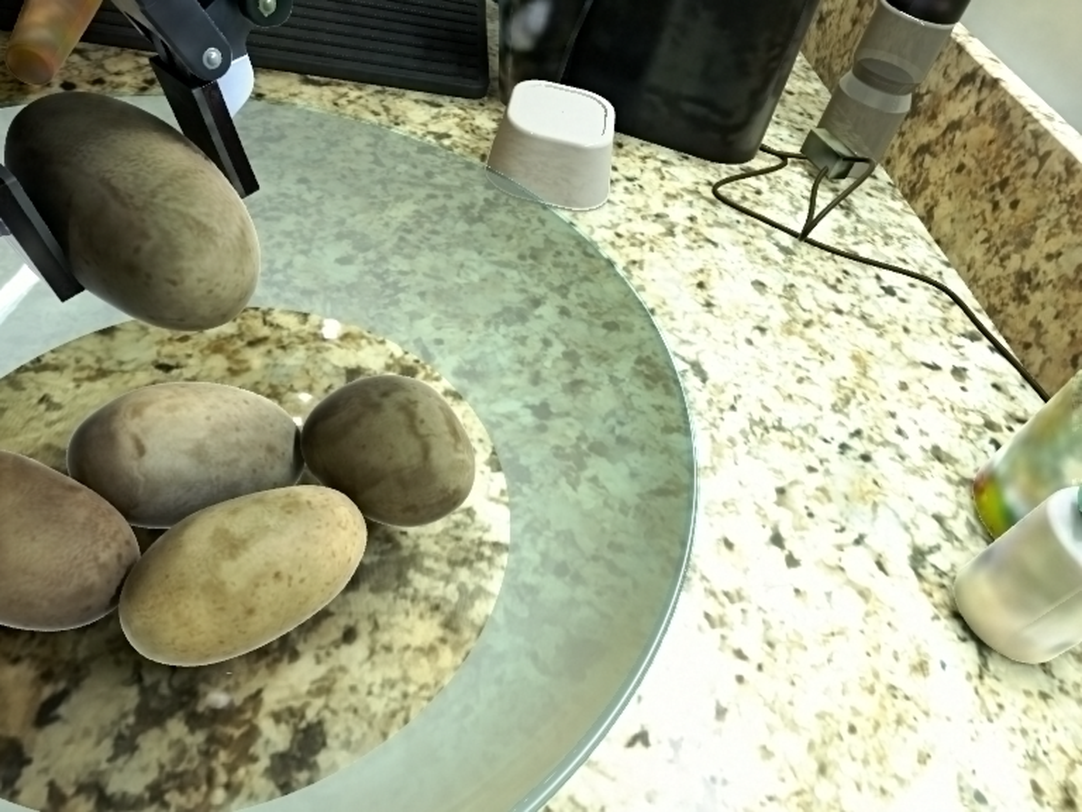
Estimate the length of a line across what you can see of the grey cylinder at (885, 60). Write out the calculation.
Real size ≈ 5.2 cm
Edge pixels: (858, 45), (922, 82)
Size in the image = √((922 − 858)² + (82 − 45)²) = 74 px
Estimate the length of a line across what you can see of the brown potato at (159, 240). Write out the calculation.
Real size ≈ 7.6 cm
Edge pixels: (60, 92), (217, 326)
Size in the image = √((217 − 60)² + (326 − 92)²) = 282 px
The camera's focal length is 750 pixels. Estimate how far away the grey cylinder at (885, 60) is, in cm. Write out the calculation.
Distance from the camera = focal length × real size / size in the image = 750 × 5.2 / 74 = 52.7 cm
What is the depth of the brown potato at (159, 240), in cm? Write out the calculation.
Distance from the camera = focal length × real size / size in the image = 750 × 7.6 / 282 = 20.2 cm
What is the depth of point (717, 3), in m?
0.480
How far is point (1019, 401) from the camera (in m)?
0.436
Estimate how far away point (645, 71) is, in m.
0.520
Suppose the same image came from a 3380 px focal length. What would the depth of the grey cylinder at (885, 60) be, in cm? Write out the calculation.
Distance from the camera = focal length × real size / size in the image = 3380 × 5.2 / 74 = 237.5 cm
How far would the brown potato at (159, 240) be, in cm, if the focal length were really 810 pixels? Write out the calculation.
Distance from the camera = focal length × real size / size in the image = 810 × 7.6 / 282 = 21.8 cm
